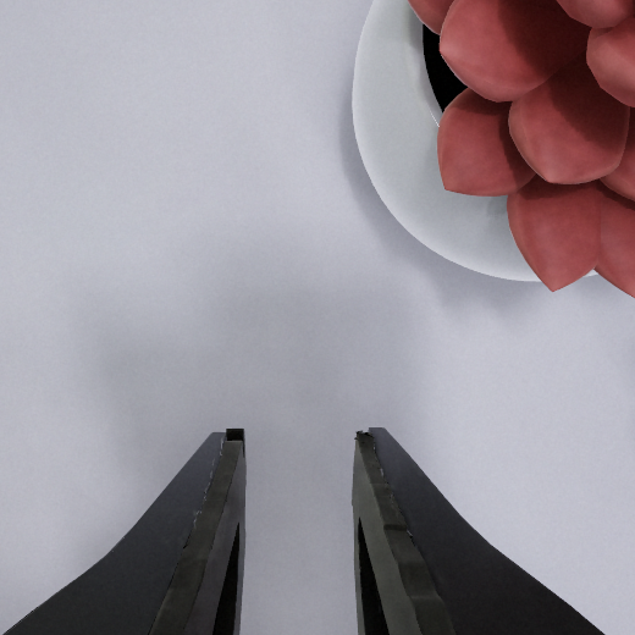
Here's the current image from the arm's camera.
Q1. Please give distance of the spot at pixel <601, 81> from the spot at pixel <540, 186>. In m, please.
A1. About 0.017 m apart.

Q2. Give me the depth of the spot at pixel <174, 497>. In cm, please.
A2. Approximately 7.3 cm.

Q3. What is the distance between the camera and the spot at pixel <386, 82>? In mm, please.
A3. The camera is 89 mm from the spot at pixel <386, 82>.

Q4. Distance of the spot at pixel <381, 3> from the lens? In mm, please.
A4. Maybe 92 mm.

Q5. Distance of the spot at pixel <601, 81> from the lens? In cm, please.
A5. Somewhere near 6.5 cm.

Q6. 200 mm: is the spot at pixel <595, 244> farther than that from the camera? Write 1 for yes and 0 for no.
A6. 0

